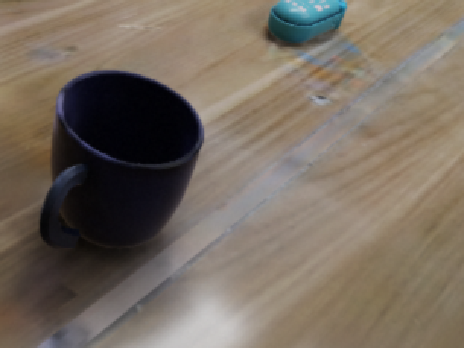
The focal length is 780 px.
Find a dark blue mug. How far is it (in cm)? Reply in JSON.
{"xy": [108, 196], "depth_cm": 42.7}
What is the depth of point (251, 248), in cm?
51.0
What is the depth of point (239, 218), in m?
0.531
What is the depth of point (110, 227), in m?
0.447
